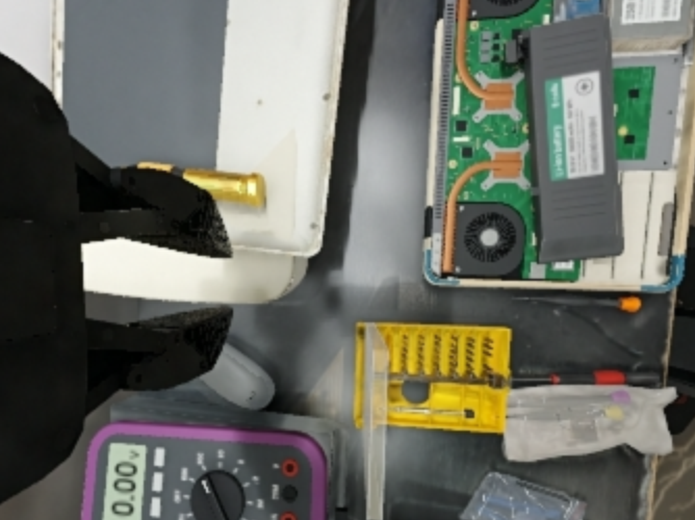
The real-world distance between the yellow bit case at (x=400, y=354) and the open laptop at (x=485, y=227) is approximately 154 millimeters.
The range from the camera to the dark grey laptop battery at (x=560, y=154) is 310 millimeters.
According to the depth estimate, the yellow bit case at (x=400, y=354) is 322 millimeters from the camera.
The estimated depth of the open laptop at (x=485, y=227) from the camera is 322 millimeters.
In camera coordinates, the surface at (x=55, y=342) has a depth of 57 millimeters.
